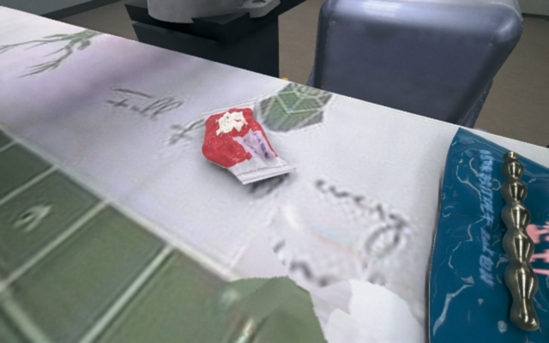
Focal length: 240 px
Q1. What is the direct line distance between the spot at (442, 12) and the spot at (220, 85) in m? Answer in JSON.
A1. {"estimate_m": 0.230}

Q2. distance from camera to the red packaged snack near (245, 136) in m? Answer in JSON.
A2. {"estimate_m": 0.137}

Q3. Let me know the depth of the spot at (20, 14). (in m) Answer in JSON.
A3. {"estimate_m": 0.353}

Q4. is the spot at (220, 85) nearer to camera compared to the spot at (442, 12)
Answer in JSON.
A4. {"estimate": true}

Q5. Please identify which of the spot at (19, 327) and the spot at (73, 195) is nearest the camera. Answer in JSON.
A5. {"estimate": "spot at (19, 327)"}

